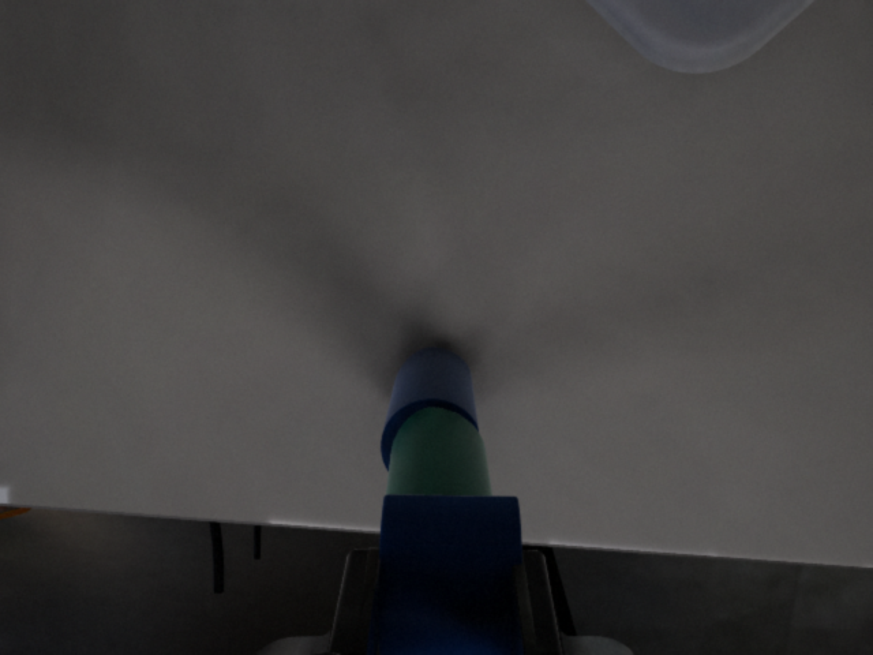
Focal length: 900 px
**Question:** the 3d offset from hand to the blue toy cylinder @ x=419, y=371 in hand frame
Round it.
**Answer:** left: 1 cm, then up: 1 cm, then forward: 11 cm

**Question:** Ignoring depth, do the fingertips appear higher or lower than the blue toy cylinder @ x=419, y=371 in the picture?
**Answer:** lower

